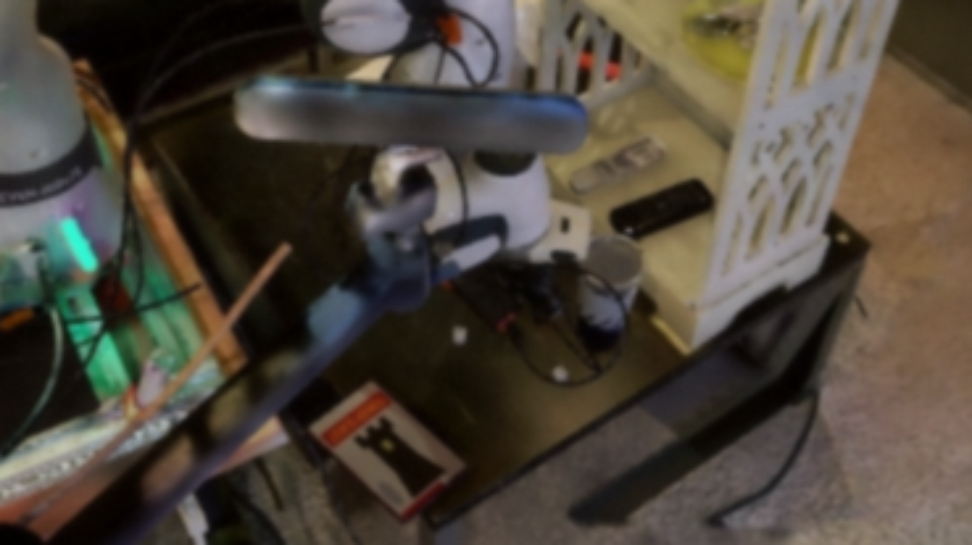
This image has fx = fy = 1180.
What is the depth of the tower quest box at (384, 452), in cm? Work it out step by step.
Physical size ≈ 10.5 cm
Opposite edges: (357, 481), (415, 420)
Apparent size = √((415 - 357)² + (481 - 420)²) = 84 px
Depth = focal length · physical size / apparent size = 1180 · 10.5 / 84 = 147.5 cm
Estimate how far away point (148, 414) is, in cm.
53.4
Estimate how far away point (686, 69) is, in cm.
142.9
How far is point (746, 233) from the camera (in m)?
1.538
